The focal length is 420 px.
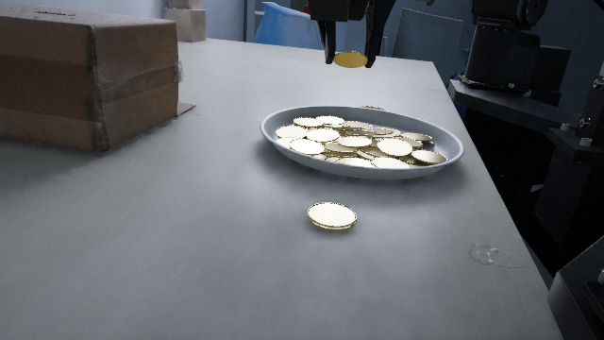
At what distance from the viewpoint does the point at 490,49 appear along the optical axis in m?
0.640

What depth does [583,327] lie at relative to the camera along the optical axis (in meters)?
0.178

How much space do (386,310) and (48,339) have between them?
0.492 ft

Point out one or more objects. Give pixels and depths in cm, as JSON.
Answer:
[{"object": "light grey plate", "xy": [374, 118], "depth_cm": 50.4}, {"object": "brown cardboard box", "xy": [119, 65], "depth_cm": 35.6}, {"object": "gold coin", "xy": [343, 60], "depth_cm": 40.8}]

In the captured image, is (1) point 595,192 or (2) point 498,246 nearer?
(2) point 498,246

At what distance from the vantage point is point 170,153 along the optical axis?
37.5 cm

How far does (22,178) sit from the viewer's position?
307mm

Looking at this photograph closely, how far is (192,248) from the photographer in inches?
9.52

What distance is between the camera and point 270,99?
0.592m

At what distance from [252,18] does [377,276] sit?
1.697 meters

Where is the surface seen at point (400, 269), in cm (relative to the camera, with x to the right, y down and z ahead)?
(5.6, 5.7, 23.9)

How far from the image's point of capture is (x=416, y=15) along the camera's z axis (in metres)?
2.082

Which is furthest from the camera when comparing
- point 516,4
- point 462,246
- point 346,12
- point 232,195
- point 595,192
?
point 516,4

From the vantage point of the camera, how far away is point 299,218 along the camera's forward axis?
0.284m

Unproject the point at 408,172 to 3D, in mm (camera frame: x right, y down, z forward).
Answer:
(86, 2, 342)

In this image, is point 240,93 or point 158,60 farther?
point 240,93

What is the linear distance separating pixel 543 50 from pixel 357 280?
202.6cm

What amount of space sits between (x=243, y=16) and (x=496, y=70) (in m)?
1.262
